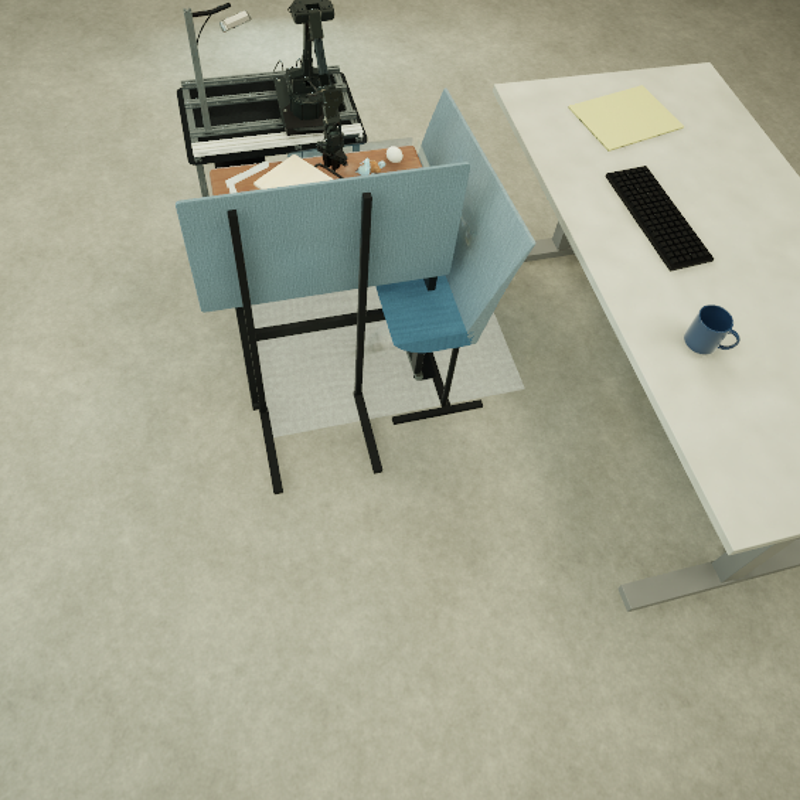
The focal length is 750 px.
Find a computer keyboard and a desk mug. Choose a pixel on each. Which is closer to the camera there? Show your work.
Computer keyboard: pixel (649, 190), depth ≈ 203.2 cm
Desk mug: pixel (703, 339), depth ≈ 170.5 cm
Depths: 170.5 < 203.2
Closer: desk mug
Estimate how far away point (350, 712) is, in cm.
191.6
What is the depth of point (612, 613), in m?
2.111
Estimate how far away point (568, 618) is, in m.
2.095
